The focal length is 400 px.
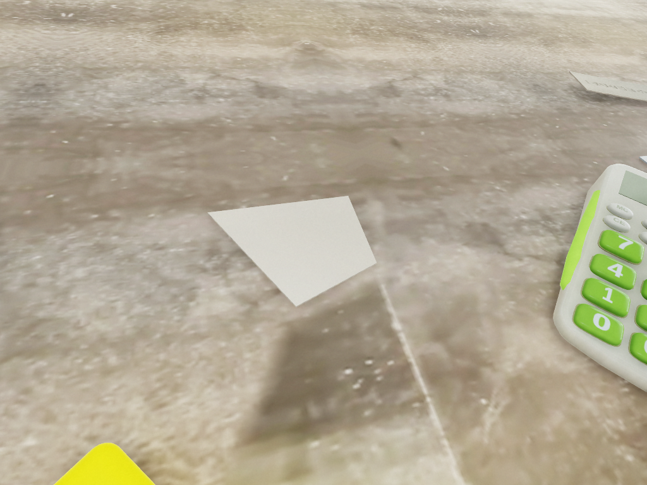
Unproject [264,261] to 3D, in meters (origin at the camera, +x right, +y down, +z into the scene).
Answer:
(-0.029, 0.009, 0.197)

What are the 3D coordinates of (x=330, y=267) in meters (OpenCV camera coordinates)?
(0.003, 0.012, 0.200)

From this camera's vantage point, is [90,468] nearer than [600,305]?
Yes

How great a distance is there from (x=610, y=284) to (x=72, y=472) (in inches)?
9.15

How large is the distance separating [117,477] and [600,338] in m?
0.195

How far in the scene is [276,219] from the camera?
0.711ft

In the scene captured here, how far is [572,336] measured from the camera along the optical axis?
0.604 feet

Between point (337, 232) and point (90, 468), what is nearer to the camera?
point (90, 468)

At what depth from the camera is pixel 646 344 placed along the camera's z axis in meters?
0.178

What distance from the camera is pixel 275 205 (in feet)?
0.734

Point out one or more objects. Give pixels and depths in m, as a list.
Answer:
- steel ruler (604,83): 0.380 m

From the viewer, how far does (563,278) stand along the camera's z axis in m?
0.203

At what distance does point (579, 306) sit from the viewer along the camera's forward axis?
0.619ft

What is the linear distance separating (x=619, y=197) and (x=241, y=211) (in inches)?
8.64

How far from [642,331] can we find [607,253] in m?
0.043

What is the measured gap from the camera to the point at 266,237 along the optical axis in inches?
8.16

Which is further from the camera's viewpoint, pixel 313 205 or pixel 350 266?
pixel 313 205

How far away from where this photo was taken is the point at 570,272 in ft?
0.668
